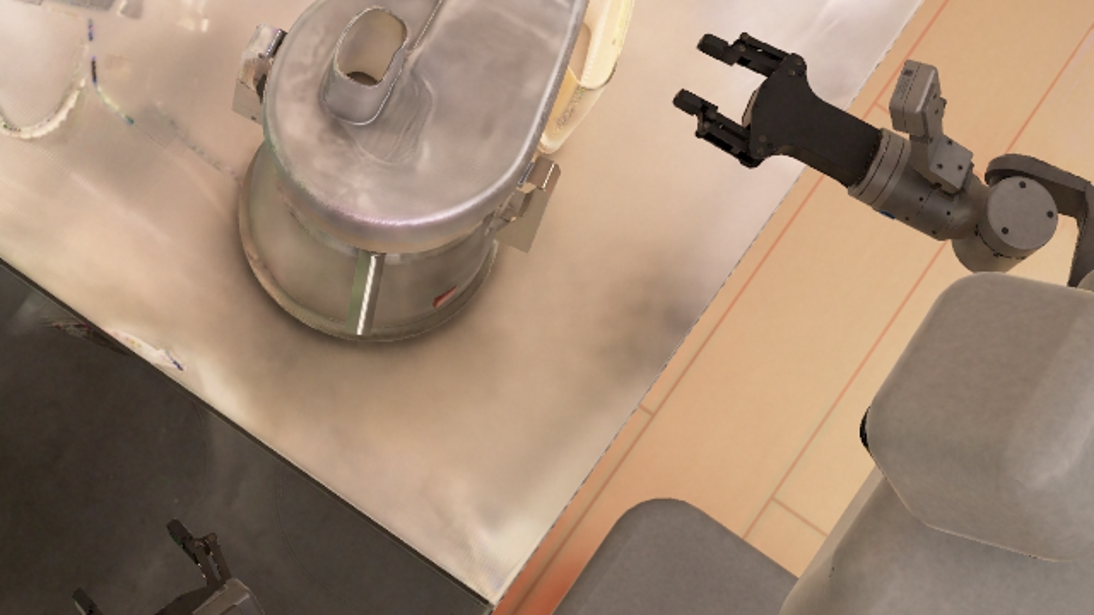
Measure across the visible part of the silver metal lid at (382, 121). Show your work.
Real size: about 20.6 cm
Edge pixels: (261, 121), (548, 121)
Size in pixels = 548 - 261 = 287 px
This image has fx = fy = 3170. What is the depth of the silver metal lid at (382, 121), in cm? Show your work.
Distance = focal length * real size / size in pixels = 3170 * 20.6 / 287 = 227.5 cm
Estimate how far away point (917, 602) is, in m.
1.978
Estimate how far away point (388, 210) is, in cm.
226.2
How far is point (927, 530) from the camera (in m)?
1.991
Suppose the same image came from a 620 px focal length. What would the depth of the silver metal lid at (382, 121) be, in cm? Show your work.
Distance = focal length * real size / size in pixels = 620 * 20.6 / 287 = 44.5 cm
